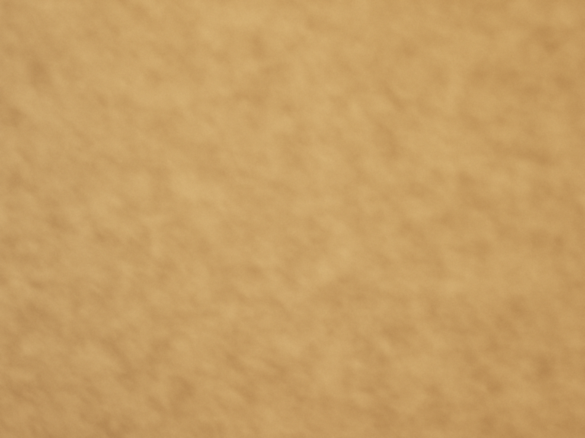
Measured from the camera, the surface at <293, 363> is 16.6 inches away.
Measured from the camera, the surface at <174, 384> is 17.3 inches away.
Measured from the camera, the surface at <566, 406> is 15.6 inches away.
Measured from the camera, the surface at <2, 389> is 18.2 inches away.
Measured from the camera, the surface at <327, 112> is 14.9 inches away.
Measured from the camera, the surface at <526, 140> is 14.3 inches away.
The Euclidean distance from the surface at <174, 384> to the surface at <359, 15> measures 4.3 inches.
